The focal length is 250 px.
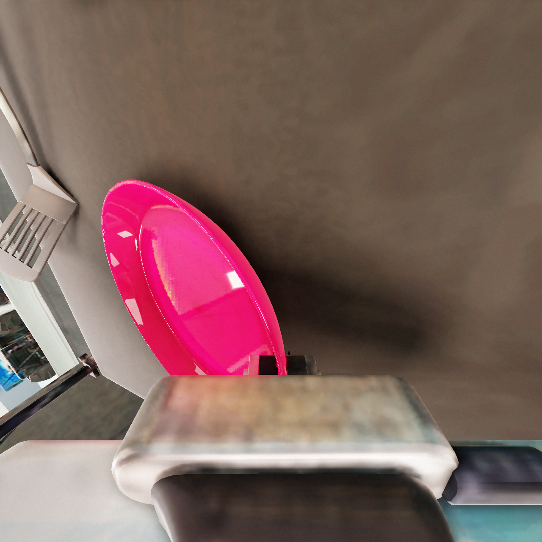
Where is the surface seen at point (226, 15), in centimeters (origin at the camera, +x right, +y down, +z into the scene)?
(-2.2, -12.6, 12.3)

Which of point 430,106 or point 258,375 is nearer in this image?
point 258,375

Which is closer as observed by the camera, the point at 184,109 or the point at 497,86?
the point at 497,86

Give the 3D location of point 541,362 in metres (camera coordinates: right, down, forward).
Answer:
(0.138, 0.047, 0.128)

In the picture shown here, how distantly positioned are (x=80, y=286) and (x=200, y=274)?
0.899ft

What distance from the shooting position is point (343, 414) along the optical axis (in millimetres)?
67

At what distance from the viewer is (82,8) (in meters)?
0.156

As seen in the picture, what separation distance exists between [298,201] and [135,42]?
0.137 meters

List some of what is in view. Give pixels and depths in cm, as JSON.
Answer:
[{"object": "pink plate", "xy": [150, 260], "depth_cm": 20.7}]

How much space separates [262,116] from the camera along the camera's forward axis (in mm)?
136

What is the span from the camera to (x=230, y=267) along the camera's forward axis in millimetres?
141

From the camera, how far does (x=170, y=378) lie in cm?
7.9

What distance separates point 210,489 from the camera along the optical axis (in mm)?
54

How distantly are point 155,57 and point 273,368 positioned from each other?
19.0 centimetres

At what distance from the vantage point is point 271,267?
17.9 cm

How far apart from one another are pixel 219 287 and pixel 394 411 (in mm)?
114

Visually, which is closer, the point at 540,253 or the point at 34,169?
the point at 540,253

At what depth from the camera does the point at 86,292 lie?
33.8cm
